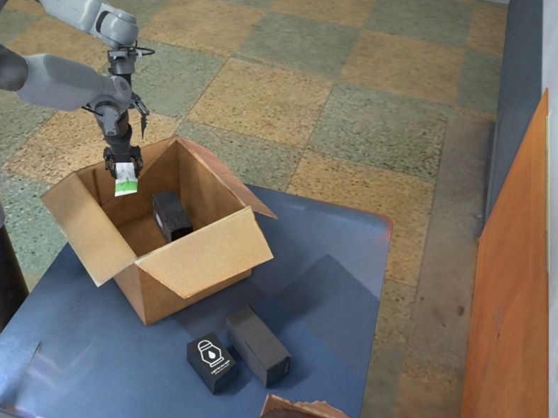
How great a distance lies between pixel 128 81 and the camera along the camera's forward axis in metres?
1.550

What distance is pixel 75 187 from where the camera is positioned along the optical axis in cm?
163.4

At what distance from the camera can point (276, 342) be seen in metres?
1.552

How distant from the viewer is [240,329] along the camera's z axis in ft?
5.148

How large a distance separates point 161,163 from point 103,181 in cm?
19.1

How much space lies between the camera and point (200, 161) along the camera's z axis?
68.85 inches

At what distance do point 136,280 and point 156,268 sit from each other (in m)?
0.115

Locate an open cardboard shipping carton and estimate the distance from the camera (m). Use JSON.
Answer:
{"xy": [209, 256], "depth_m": 1.515}

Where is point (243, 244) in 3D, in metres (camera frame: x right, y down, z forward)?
(-0.093, 0.090, 1.557)

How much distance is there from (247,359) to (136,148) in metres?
0.614

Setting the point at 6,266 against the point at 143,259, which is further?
the point at 6,266

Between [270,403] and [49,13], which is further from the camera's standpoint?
[49,13]

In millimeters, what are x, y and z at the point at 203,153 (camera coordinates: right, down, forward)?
(-233, -172, 1842)

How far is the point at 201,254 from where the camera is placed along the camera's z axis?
1.510 m

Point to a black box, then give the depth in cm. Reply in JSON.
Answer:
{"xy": [221, 363], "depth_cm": 152.3}

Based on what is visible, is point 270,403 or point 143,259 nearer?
point 270,403

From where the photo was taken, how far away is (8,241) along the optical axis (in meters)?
1.697

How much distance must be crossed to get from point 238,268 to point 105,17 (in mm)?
723

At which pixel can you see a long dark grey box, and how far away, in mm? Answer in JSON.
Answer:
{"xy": [269, 351], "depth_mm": 1536}

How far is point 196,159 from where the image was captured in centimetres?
177.5
